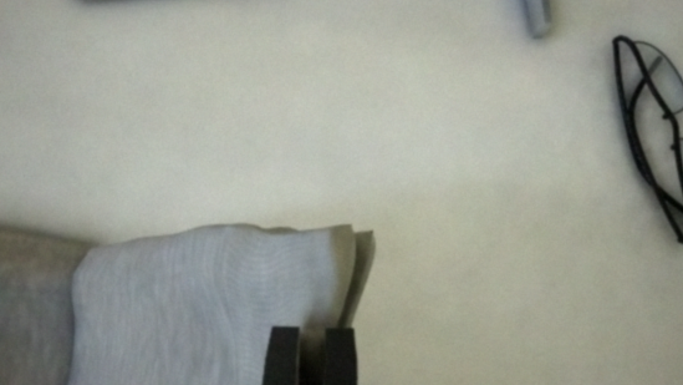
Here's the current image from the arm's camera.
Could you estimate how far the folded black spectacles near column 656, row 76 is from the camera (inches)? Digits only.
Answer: 18.0
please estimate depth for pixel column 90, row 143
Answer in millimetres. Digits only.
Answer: 434
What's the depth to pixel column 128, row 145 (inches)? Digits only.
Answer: 17.2
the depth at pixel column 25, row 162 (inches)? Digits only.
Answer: 16.8
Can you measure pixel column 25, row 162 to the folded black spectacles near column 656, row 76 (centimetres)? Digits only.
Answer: 40.4
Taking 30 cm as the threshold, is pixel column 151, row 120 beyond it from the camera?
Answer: yes
